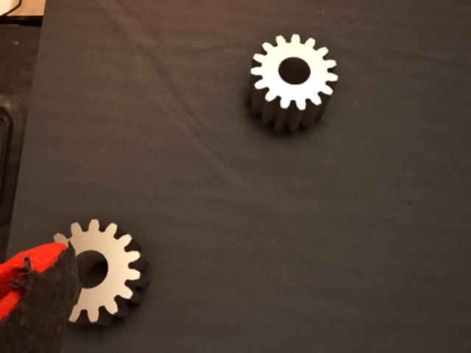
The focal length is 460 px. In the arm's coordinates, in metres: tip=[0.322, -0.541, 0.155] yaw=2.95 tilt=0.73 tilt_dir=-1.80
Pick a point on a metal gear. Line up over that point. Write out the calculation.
Metal gear: at (103, 241)
Going straight down, the gripper lands at: (249, 302)
Offset right in the picture ≈ -0.061 m
Offset up in the picture ≈ 0.023 m
Picture right, in the arm's axes = (cos(yaw), sin(yaw)) = (cos(2.95), sin(2.95)) = (-0.982, 0.190)
Picture up, in the arm's axes = (-sin(yaw), cos(yaw)) = (-0.190, -0.982)
Move = offset right × picture right + offset up × picture up = -0.061 × (-0.982, 0.190) + 0.023 × (-0.190, -0.982) = (0.056, -0.034) m
New position = tip + move = (0.322, -0.541) + (0.056, -0.034) = (0.378, -0.575) m
Length of the move = √(0.056² + (-0.034)²) = 0.066 m
Already lined up (within 0.02 m)? 0.066 ≥ 0.02, so no
